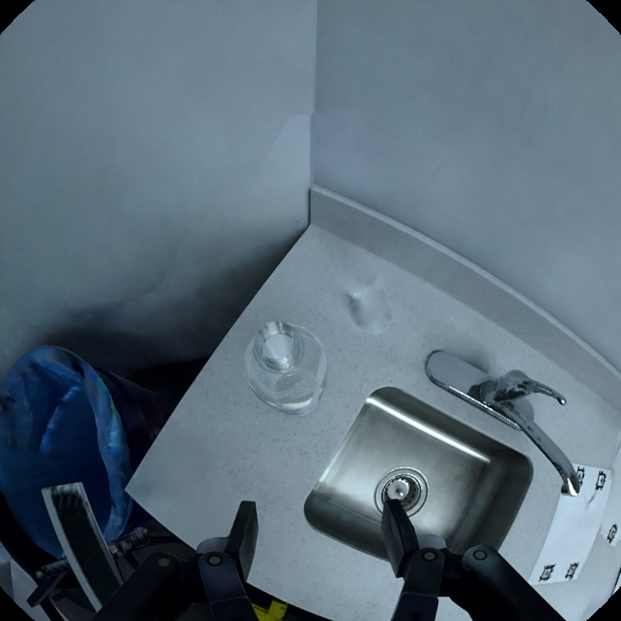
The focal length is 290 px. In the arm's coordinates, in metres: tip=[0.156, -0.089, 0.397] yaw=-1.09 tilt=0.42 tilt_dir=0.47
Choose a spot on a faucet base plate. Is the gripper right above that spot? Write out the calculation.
Faucet base plate: at (458, 378)
Going straight down, the gripper lands at: (312, 454)
Error right in the picture ≈ 0.244 m
Error up in the picture ≈ 0.106 m
Picture right, in the arm's axes = (cos(yaw), sin(yaw)) = (cos(-1.09), sin(-1.09)) = (0.462, -0.887)
Picture up, in the arm's axes = (-sin(yaw), cos(yaw)) = (0.887, 0.462)
Move = error right * picture right + error up * picture up = 0.244 * (0.462, -0.887) + 0.106 * (0.887, 0.462) = (0.207, -0.167) m
New position = tip + move = (0.156, -0.089) + (0.207, -0.167) = (0.363, -0.256) m
Distance to move = sqrt(0.207^2 + (-0.167)^2) = 0.266 m
Lined up (within 0.02 m)? 0.266 >= 0.02, so no
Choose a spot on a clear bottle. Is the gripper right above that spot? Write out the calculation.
Clear bottle: at (276, 368)
Going straight down, the gripper lands at: (312, 454)
Error right in the picture ≈ -0.025 m
Error up in the picture ≈ 0.080 m
Picture right, in the arm's axes = (cos(yaw), sin(yaw)) = (cos(-1.09), sin(-1.09)) = (0.462, -0.887)
Picture up, in the arm's axes = (-sin(yaw), cos(yaw)) = (0.887, 0.462)
Move = error right * picture right + error up * picture up = -0.025 * (0.462, -0.887) + 0.080 * (0.887, 0.462) = (0.059, 0.059) m
New position = tip + move = (0.156, -0.089) + (0.059, 0.059) = (0.215, -0.030) m
Distance to move = sqrt(0.059^2 + 0.059^2) = 0.083 m
Lined up (within 0.02 m)? 0.083 >= 0.02, so no
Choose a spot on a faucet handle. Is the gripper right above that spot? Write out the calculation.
Faucet handle: at (504, 391)
Going straight down, the gripper lands at: (312, 454)
Error right in the picture ≈ 0.287 m
Error up in the picture ≈ 0.069 m
Picture right, in the arm's axes = (cos(yaw), sin(yaw)) = (cos(-1.09), sin(-1.09)) = (0.462, -0.887)
Picture up, in the arm's axes = (-sin(yaw), cos(yaw)) = (0.887, 0.462)
Move = error right * picture right + error up * picture up = 0.287 * (0.462, -0.887) + 0.069 * (0.887, 0.462) = (0.194, -0.223) m
New position = tip + move = (0.156, -0.089) + (0.194, -0.223) = (0.350, -0.312) m
Distance to move = sqrt(0.194^2 + (-0.223)^2) = 0.296 m
Lined up (within 0.02 m)? 0.296 >= 0.02, so no
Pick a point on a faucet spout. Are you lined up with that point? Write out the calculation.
Faucet spout: at (563, 468)
Going straight down, the gripper lands at: (312, 454)
Error right in the picture ≈ 0.355 m
Error up in the picture ≈ -0.065 m
Picture right, in the arm's axes = (cos(yaw), sin(yaw)) = (cos(-1.09), sin(-1.09)) = (0.462, -0.887)
Picture up, in the arm's axes = (-sin(yaw), cos(yaw)) = (0.887, 0.462)
Move = error right * picture right + error up * picture up = 0.355 * (0.462, -0.887) + (-0.065) * (0.887, 0.462) = (0.106, -0.345) m
New position = tip + move = (0.156, -0.089) + (0.106, -0.345) = (0.262, -0.434) m
Distance to move = sqrt(0.106^2 + (-0.345)^2) = 0.361 m
Lined up (within 0.02 m)? 0.361 >= 0.02, so no
